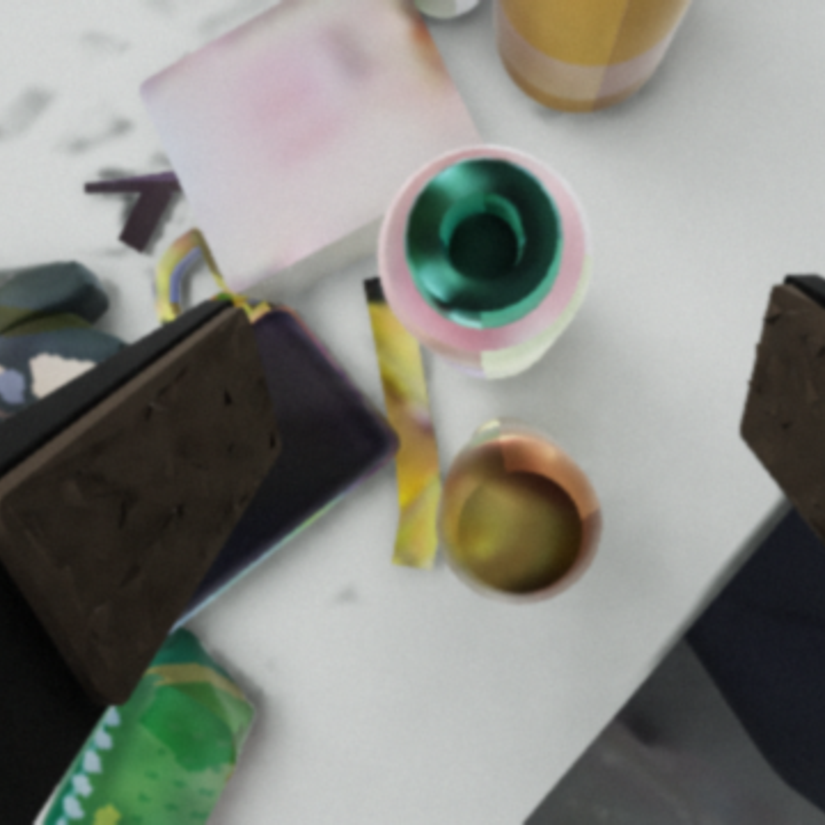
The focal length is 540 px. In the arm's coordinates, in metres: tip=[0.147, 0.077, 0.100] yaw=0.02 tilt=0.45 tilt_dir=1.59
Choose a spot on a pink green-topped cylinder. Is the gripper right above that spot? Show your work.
Pink green-topped cylinder: pixel (484, 221)
Going straight down, the gripper lands at: (500, 374)
Offset right in the image ≈ -0.002 m
Offset up in the image ≈ 0.032 m
Image right, in the arm's axes = (cos(yaw), sin(yaw)) = (cos(0.02), sin(0.02)) = (1.000, 0.020)
Image up, in the arm's axes = (-sin(yaw), cos(yaw)) = (-0.020, 1.000)
Move = offset right × image right + offset up × image up = -0.002 × (1.000, 0.020) + 0.032 × (-0.020, 1.000) = (-0.003, 0.032) m
Target = tip + move = (0.147, 0.077) + (-0.003, 0.032) = (0.144, 0.109) m
Distance to move = √((-0.003)² + 0.032²) = 0.032 m
Lined up (within 0.02 m)? 0.032 ≥ 0.02, so no
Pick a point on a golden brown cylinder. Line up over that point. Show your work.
Golden brown cylinder: pixel (535, 519)
Going straight down, the gripper lands at: (500, 374)
Offset right in the image ≈ 0.005 m
Offset up in the image ≈ -0.029 m
Image right, in the arm's axes = (cos(yaw), sin(yaw)) = (cos(0.02), sin(0.02)) = (1.000, 0.020)
Image up, in the arm's axes = (-sin(yaw), cos(yaw)) = (-0.020, 1.000)
Move = offset right × image right + offset up × image up = 0.005 × (1.000, 0.020) + (-0.029) × (-0.020, 1.000) = (0.006, -0.029) m
Target = tip + move = (0.147, 0.077) + (0.006, -0.029) = (0.153, 0.048) m
Distance to move = √(0.006² + (-0.029)²) = 0.030 m
Lined up before the move (within 0.02 m)? 0.030 ≥ 0.02, so no
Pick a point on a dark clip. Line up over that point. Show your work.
Dark clip: pixel (161, 182)
Going straight down, the gripper lands at: (500, 374)
Offset right in the image ≈ -0.133 m
Offset up in the image ≈ 0.082 m
Image right, in the arm's axes = (cos(yaw), sin(yaw)) = (cos(0.02), sin(0.02)) = (1.000, 0.020)
Image up, in the arm's axes = (-sin(yaw), cos(yaw)) = (-0.020, 1.000)
Move = offset right × image right + offset up × image up = -0.133 × (1.000, 0.020) + 0.082 × (-0.020, 1.000) = (-0.135, 0.079) m
Target = tip + move = (0.147, 0.077) + (-0.135, 0.079) = (0.012, 0.156) m
Distance to move = √((-0.135)² + 0.079²) = 0.156 m
Lined up before the move (within 0.02 m)? 0.156 ≥ 0.02, so no
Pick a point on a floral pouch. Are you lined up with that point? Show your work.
Floral pouch: pixel (19, 344)
Going straight down, the gripper lands at: (500, 374)
Offset right in the image ≈ -0.174 m
Offset up in the image ≈ 0.016 m
Image right, in the arm's axes = (cos(yaw), sin(yaw)) = (cos(0.02), sin(0.02)) = (1.000, 0.020)
Image up, in the arm's axes = (-sin(yaw), cos(yaw)) = (-0.020, 1.000)
Move = offset right × image right + offset up × image up = -0.174 × (1.000, 0.020) + 0.016 × (-0.020, 1.000) = (-0.174, 0.013) m
Target = tip + move = (0.147, 0.077) + (-0.174, 0.013) = (-0.027, 0.090) m
Distance to move = √((-0.174)² + 0.013²) = 0.174 m
Lined up (within 0.02 m)? 0.174 ≥ 0.02, so no
